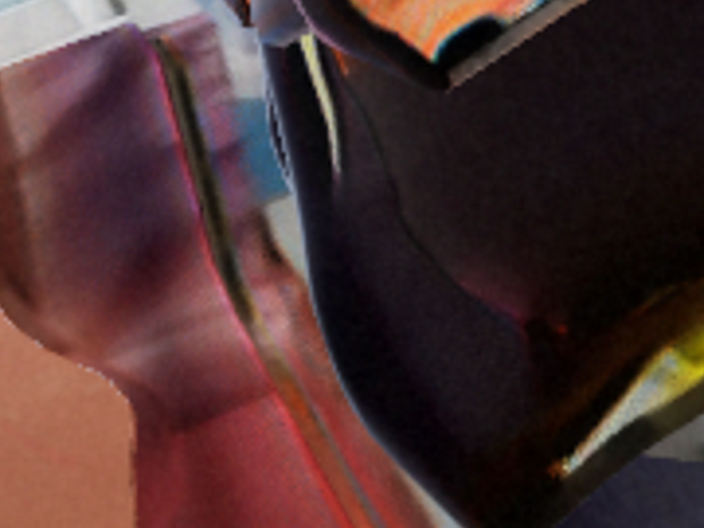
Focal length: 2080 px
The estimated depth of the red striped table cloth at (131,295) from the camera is 0.662 metres.
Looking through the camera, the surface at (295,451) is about 0.607 metres away.
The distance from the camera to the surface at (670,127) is 0.536 metres.
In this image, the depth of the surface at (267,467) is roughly 0.606 metres.
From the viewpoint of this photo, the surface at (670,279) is 0.504 metres away.
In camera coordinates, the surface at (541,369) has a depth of 0.513 metres.
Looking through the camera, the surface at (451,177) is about 0.555 metres away.
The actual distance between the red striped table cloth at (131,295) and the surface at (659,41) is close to 0.195 metres.
